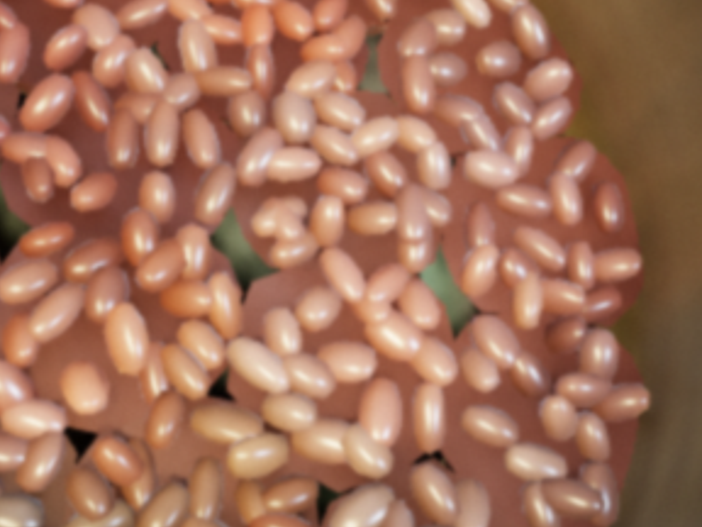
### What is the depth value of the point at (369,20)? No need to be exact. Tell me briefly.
Its depth is about 21 cm.

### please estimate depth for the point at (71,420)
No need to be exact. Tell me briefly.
The depth is 17 cm.

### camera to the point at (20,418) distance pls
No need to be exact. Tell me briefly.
The camera is 17 cm from the point at (20,418).

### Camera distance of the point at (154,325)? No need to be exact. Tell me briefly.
Around 18 cm.

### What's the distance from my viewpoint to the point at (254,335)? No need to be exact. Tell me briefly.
About 19 cm from the camera.

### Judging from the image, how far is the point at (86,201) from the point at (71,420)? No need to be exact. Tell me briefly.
About 4 cm.

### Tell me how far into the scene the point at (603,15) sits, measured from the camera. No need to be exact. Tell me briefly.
I'd say 20 cm.

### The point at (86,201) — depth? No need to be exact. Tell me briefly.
The camera is 18 cm from the point at (86,201).

